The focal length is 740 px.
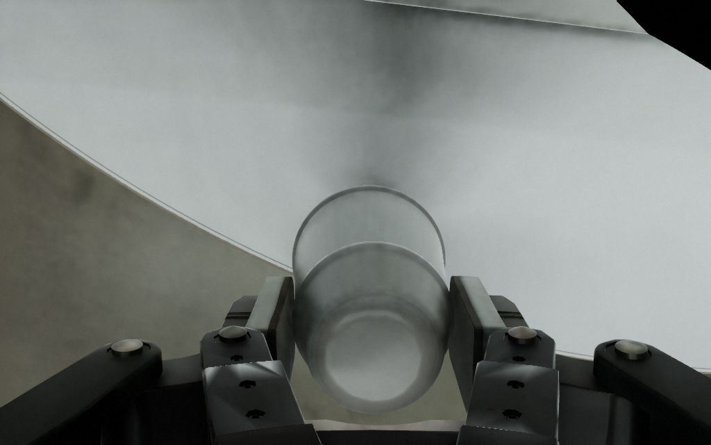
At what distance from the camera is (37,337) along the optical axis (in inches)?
42.13

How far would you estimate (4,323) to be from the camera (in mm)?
1065

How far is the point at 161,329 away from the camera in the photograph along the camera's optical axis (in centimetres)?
106.8

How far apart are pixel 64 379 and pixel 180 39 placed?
16.3 cm

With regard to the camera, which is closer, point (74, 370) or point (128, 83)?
point (74, 370)

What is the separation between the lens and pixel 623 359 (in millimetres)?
131

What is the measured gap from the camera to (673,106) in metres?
0.264

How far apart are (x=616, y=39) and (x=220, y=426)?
214mm

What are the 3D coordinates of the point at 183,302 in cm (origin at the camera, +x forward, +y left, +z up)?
(105.8, 24.5, -11.3)

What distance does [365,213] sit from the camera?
0.192 metres

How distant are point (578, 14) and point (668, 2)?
0.227 metres

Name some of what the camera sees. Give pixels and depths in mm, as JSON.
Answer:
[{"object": "grey container", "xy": [342, 254], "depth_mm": 168}]

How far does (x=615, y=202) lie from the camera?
272 mm

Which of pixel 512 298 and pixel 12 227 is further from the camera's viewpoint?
pixel 12 227

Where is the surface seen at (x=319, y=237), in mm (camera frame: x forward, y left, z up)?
(190, 9, -4)

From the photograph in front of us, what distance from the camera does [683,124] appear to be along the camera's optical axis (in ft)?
0.871

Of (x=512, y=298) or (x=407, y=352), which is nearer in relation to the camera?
(x=407, y=352)

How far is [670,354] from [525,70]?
0.408 feet
